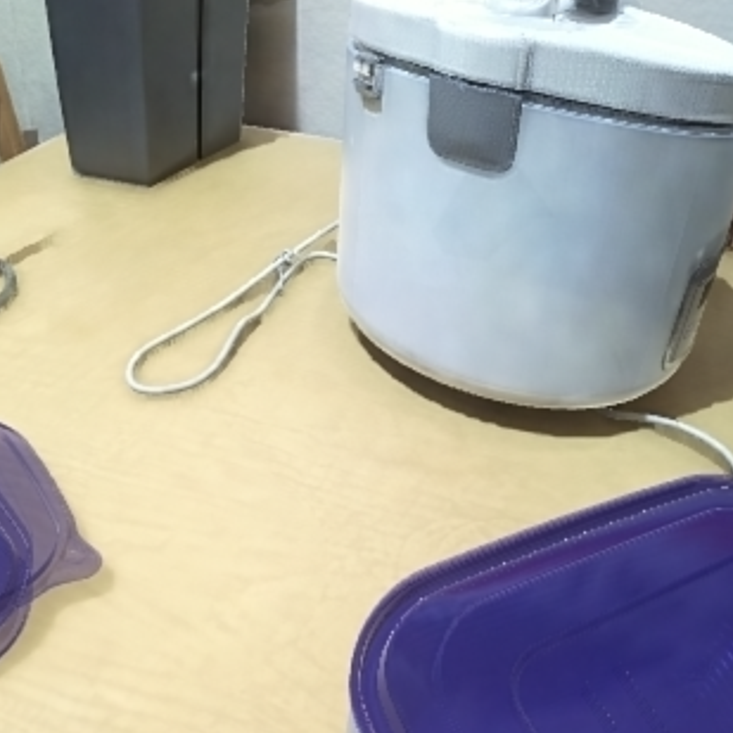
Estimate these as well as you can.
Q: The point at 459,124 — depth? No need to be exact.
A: 36 cm
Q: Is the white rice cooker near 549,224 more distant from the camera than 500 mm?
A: No
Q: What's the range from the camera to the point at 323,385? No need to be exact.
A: 48 cm
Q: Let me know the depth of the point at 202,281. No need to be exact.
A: 59 cm
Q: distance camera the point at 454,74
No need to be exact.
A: 35 cm
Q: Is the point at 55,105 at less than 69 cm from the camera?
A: No
